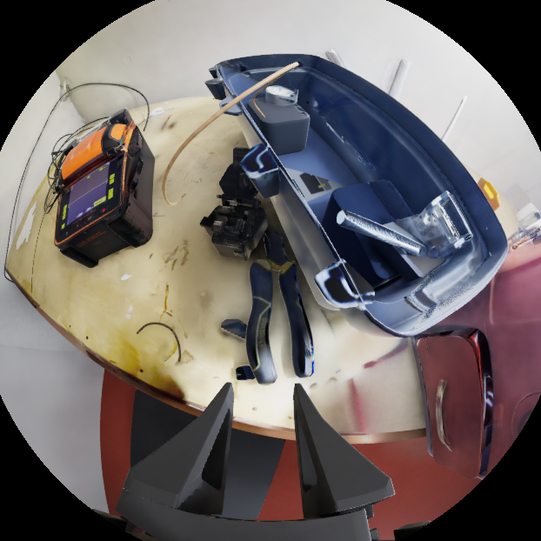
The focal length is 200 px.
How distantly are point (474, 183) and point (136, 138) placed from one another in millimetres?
384

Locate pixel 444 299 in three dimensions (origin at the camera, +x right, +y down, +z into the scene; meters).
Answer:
(0.114, 0.019, 0.098)

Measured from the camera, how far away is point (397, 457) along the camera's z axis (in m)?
0.64

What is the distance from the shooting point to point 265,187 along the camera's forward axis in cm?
11.1

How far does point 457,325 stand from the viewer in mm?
122

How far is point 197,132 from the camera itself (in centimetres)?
8.6

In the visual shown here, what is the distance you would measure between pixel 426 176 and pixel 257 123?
225mm

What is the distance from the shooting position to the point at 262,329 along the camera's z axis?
0.18m

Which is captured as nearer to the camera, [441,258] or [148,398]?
[441,258]

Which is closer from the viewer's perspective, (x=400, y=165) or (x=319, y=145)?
(x=400, y=165)

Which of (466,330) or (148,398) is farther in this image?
(148,398)

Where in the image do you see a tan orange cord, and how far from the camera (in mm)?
(211, 118), 81 mm

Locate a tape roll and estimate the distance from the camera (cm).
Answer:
(277, 96), 21.7 cm

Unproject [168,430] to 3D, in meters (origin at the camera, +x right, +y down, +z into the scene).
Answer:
(-0.390, 0.606, 0.541)

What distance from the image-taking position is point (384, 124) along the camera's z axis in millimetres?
172

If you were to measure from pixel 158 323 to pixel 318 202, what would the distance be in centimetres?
24.1

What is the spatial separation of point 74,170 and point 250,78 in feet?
0.95

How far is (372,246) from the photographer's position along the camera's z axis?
165 mm

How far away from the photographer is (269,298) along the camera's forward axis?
0.620ft
